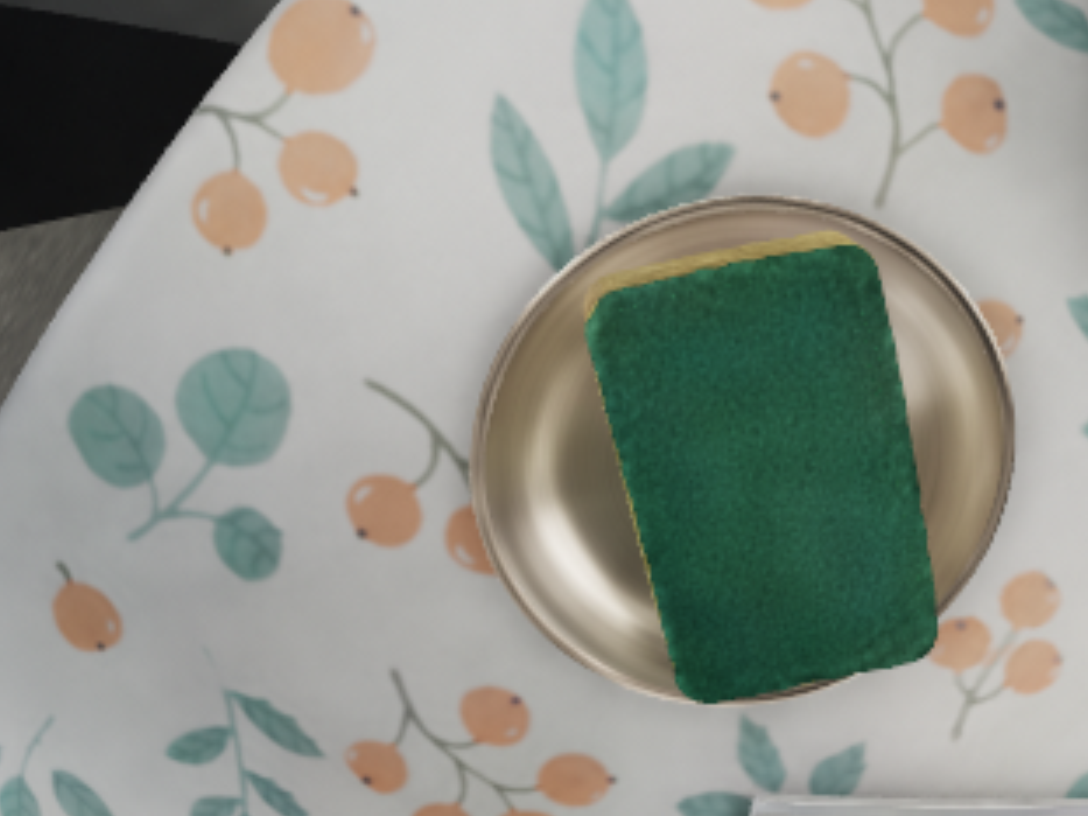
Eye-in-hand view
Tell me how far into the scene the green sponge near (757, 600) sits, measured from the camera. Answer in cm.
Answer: 23.8cm.
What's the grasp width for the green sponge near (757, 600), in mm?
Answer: 66mm.
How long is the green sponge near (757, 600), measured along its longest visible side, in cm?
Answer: 10.8cm.
